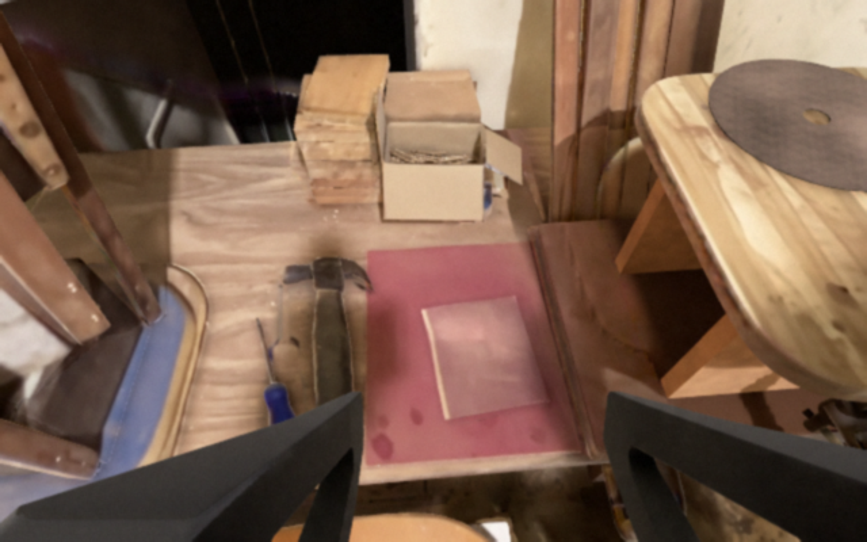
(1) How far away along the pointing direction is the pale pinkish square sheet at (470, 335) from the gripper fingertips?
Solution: approximately 15.9 inches
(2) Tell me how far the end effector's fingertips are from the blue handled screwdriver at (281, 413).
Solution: approximately 16.1 inches
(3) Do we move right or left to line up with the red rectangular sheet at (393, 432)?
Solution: left
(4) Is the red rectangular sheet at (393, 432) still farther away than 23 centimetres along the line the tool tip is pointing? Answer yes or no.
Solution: yes
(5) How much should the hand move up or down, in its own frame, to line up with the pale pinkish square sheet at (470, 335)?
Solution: down 6.0 inches
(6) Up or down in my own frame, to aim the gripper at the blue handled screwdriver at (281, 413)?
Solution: down
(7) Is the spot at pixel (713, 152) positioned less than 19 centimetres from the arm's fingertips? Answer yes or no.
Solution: no
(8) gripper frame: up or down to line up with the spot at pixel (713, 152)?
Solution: up
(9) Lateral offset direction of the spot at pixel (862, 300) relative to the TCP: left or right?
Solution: right
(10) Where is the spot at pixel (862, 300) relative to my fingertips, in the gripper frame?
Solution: right 10.6 inches, down 1.3 inches, forward 7.4 inches
